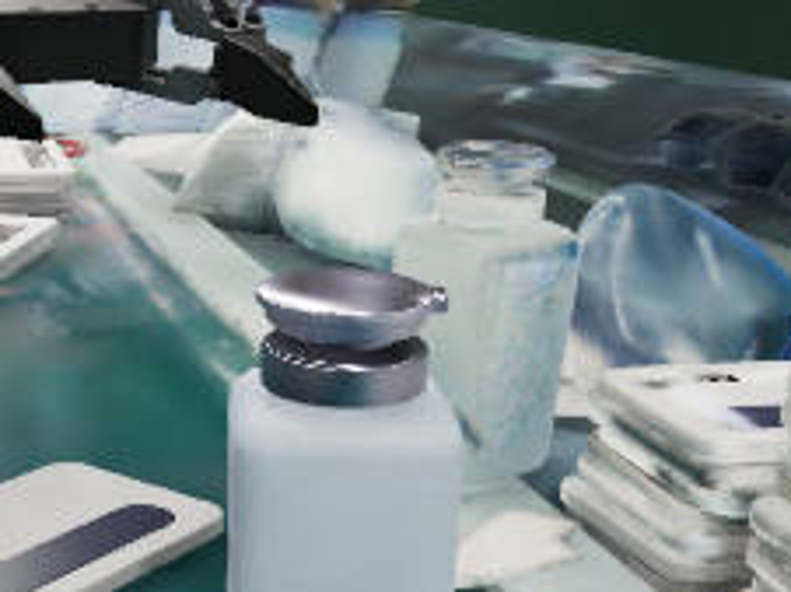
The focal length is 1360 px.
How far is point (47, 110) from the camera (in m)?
1.32
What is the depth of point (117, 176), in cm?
109.0
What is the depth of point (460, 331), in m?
0.47
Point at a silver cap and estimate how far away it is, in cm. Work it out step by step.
Location: (334, 352)
Endpoints: (263, 338), (419, 338)
Size in pixels = 419 - 263 = 156 px
Physical size ≈ 3.7 cm
Depth = focal length · physical size / size in pixels = 1360 · 3.7 / 156 = 32.3 cm
